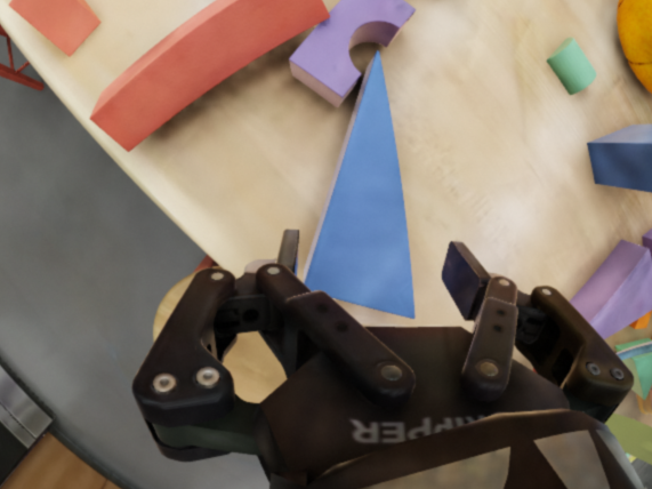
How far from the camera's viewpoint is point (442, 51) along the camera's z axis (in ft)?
0.687

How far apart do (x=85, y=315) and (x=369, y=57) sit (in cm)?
162.5

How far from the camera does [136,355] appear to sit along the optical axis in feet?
4.418

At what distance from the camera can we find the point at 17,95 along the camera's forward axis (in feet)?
3.426

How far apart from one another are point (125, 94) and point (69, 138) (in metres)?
1.394

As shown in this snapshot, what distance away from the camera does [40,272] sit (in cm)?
123.7

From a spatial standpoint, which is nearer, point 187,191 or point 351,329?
point 351,329

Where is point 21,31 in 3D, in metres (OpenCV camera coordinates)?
(-0.271, -0.189, 0.182)

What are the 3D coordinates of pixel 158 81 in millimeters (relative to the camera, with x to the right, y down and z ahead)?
(-93, -91, 163)

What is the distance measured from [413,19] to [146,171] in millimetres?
218

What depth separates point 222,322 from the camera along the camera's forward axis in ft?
0.365

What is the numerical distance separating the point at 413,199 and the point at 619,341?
0.300m

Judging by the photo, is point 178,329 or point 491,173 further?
point 491,173

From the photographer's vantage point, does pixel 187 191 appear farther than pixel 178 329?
Yes

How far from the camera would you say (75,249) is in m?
1.225

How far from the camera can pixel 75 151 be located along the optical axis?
1.134 metres

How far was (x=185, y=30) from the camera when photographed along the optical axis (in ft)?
0.507
